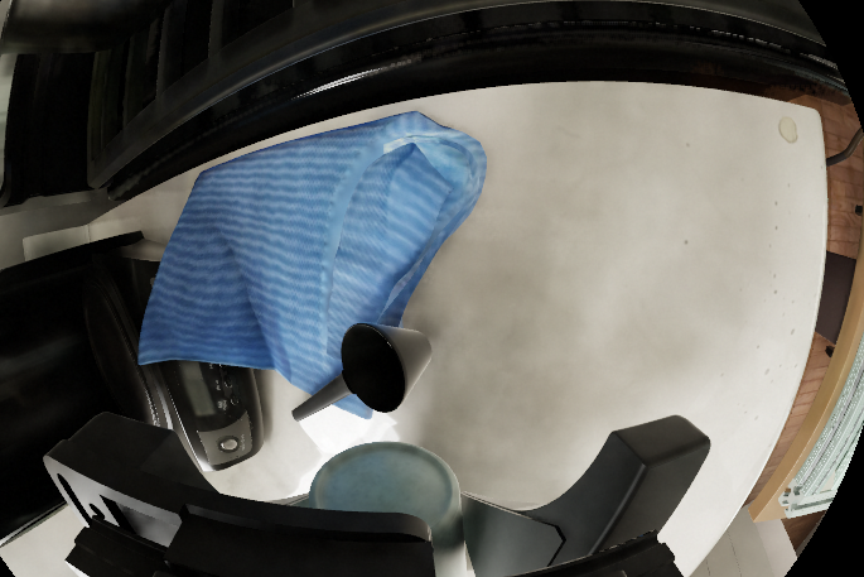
- fingers to the blue cloth at (334, 207) how far
Give it in cm. Leave out the unit.
= 13.5
- Must the jaws be moved left so they line up with the stove at (252, 61)? Yes or no?
= Yes.
- Is the pointing axis of your fingers within 4 cm of the black coffee scoop? Yes or no?
= No.
- how far forward must the claw go to be level with the black coffee scoop
Give it in cm. Leave out the unit.
= 1.5
- camera view, up or down, to get the fingers pointed at the stove at (252, 61)
= up
- Tell me the distance from the viewpoint to the stove at (252, 61). Give it in cm. Leave out the unit.
= 10.1
